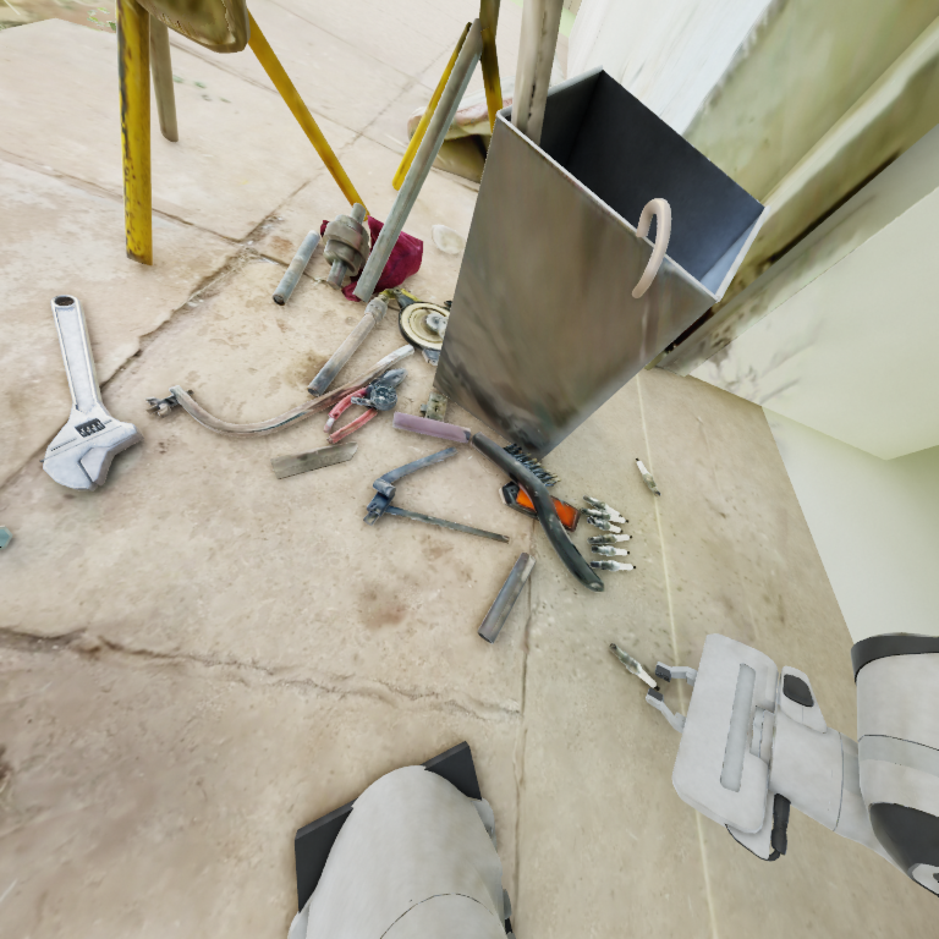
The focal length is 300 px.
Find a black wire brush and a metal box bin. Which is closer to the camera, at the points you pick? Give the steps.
Black wire brush: pixel (514, 470), depth ~ 48.4 cm
Metal box bin: pixel (589, 236), depth ~ 25.6 cm
Depths: 25.6 < 48.4
Closer to the camera: metal box bin
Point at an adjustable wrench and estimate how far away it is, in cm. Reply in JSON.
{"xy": [81, 452], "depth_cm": 33.6}
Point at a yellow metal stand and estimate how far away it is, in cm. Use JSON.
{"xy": [138, 28], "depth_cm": 36.3}
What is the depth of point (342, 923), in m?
0.21
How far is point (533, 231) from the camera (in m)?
0.28
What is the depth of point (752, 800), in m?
0.31
